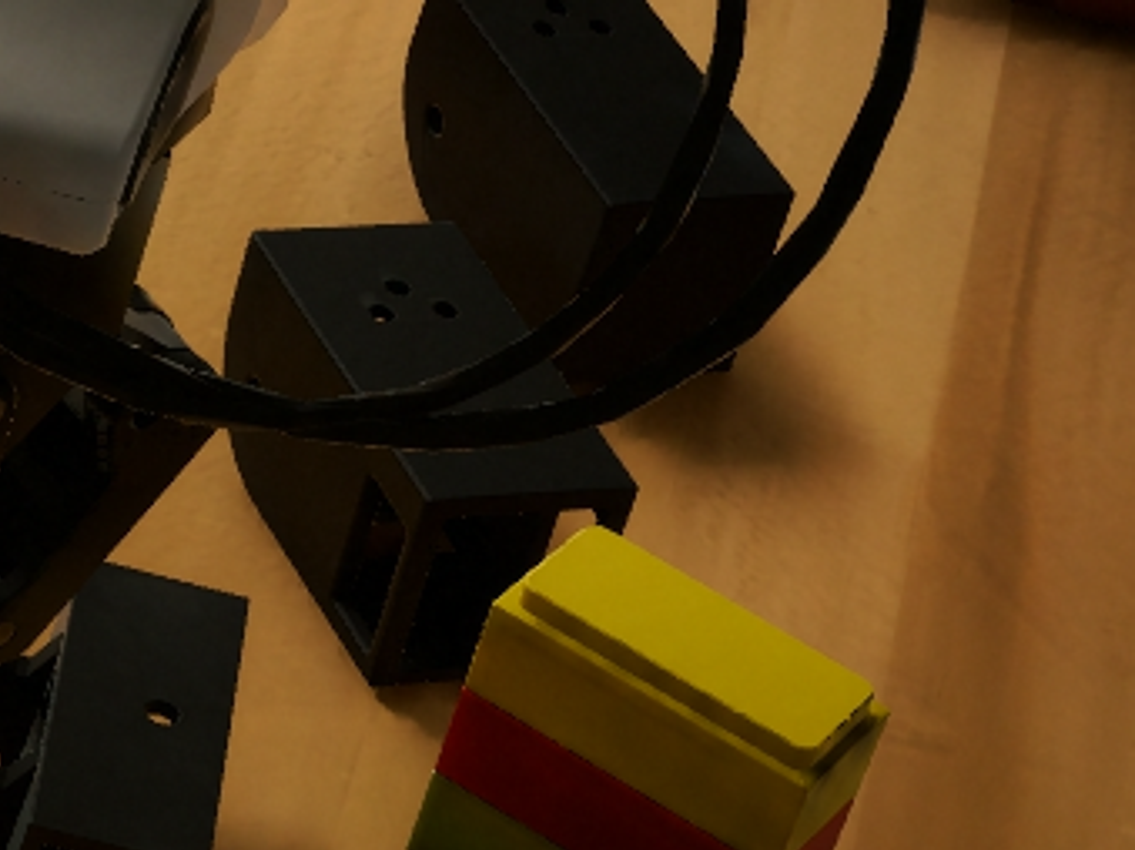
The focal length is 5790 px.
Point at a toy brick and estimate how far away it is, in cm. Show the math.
Pixel: (580, 664)
Edges: (509, 589), (853, 796)
Size in pixels = √((853 − 509)² + (796 − 589)²) = 401 px
Physical size ≈ 6.9 cm
Depth = focal length × physical size / size in pixels = 5790 × 6.9 / 401 = 99.6 cm
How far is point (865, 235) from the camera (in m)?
1.221
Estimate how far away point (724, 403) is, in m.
1.160
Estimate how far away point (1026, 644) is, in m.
1.118
